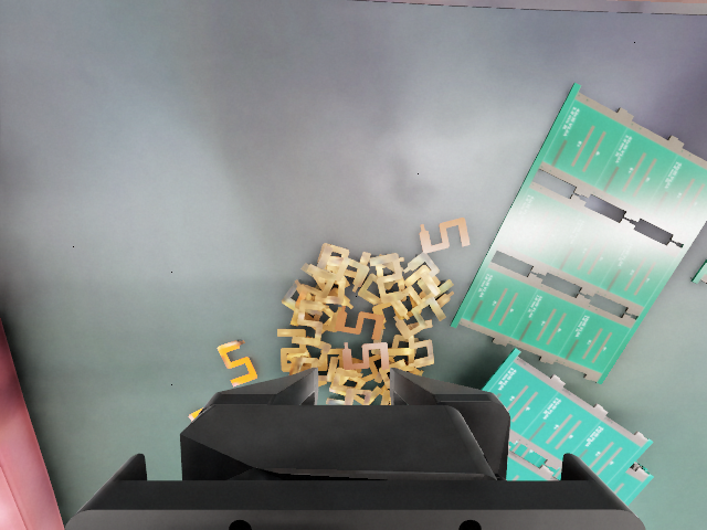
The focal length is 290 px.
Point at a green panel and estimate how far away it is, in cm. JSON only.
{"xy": [641, 269], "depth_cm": 17.8}
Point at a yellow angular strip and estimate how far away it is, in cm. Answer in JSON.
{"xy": [316, 339], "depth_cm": 17.2}
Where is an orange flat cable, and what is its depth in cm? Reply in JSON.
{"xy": [347, 353], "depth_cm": 17.7}
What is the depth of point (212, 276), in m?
0.168
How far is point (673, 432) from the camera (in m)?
0.208
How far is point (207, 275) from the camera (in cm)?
16.7
